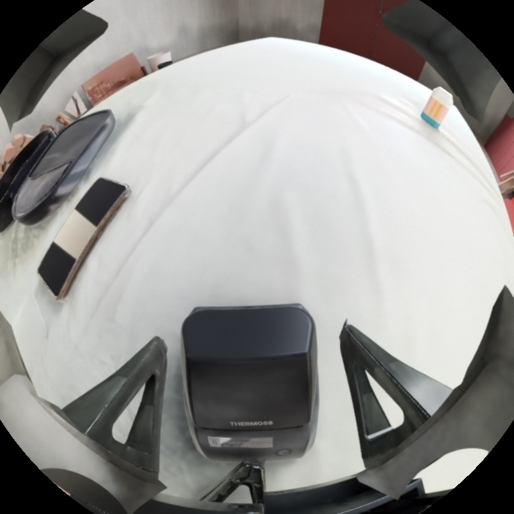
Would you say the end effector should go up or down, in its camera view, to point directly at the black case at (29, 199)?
Move the hand up.
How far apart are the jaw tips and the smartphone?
It's 0.233 metres.
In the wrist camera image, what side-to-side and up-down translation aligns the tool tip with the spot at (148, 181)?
0.131 metres to the left and 0.053 metres up to line up with the spot at (148, 181).
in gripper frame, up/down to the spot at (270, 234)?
0.003 metres up relative to the gripper axis.
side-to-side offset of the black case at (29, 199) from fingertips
I'd say 0.374 metres to the left.
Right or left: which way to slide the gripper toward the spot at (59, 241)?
The spot at (59, 241)? left.
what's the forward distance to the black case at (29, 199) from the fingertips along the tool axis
About 0.167 metres.
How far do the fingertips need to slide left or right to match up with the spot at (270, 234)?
Close to 0.021 metres to the right.
